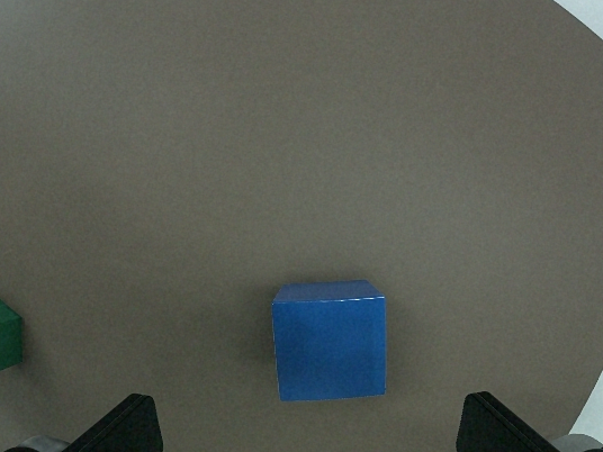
[request] What depth would a depth sensor at the camera report for the blue block @ (316, 324) in cm?
[reply] Around 12.7 centimeters
[request] Distance of the spot at pixel (494, 178) from camera < 10 centimeters?
[reply] No
[request] Using depth, how far is the blue block @ (316, 324) from the spot at pixel (569, 268) in cm?
[reply] Around 19.7 centimeters
[request] What's the range from the camera to the spot at pixel (194, 155) in cm?
[reply] Around 18.2 centimeters
[request] Find the real distance, not the image one, between the spot at pixel (494, 178) and the spot at pixel (413, 410). Answer in cm.
[reply] Around 16.3 centimeters
[request] Is the spot at pixel (86, 192) less than 9 centimeters away from where the picture was taken?
[reply] No
[request] What distance separates the spot at pixel (577, 80) from the camera in cm?
[reply] Around 17.0 centimeters
